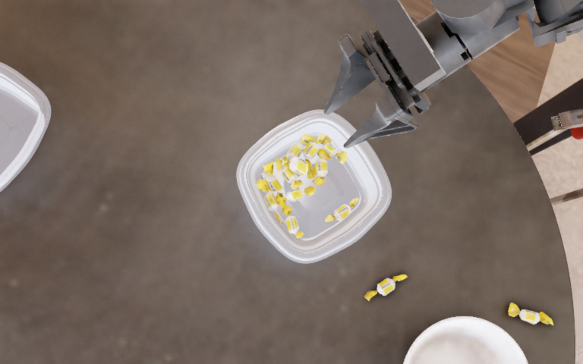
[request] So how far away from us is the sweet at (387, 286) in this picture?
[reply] 791 millimetres
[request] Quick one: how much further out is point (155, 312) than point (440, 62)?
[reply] 233 millimetres
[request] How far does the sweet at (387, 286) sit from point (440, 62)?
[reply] 349 millimetres
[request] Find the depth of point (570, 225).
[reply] 1619 millimetres
